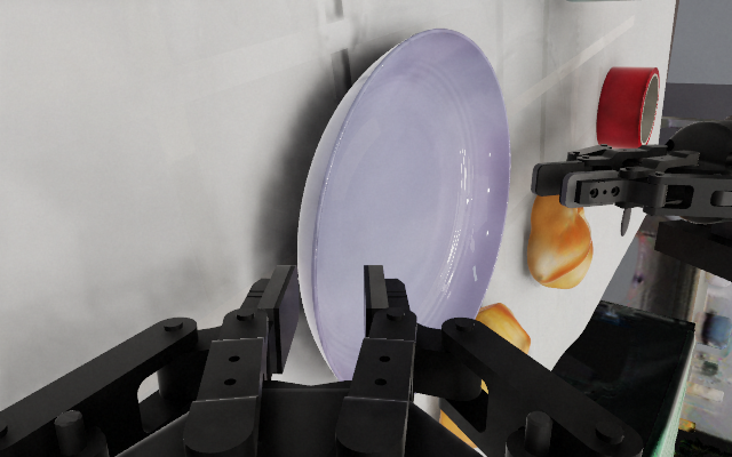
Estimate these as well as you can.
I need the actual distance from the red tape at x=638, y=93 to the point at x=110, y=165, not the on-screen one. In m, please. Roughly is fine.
Roughly 0.58 m in a straight line.
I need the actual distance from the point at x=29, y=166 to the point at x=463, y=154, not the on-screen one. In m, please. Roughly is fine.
Roughly 0.26 m in a straight line.
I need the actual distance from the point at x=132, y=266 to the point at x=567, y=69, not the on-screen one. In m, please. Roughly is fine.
Roughly 0.45 m in a straight line.
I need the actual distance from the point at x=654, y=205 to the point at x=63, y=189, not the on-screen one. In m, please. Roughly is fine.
Roughly 0.32 m in a straight line.
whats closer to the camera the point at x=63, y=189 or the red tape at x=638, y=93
The closer one is the point at x=63, y=189.
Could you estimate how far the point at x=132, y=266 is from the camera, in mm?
Estimated at 187 mm.
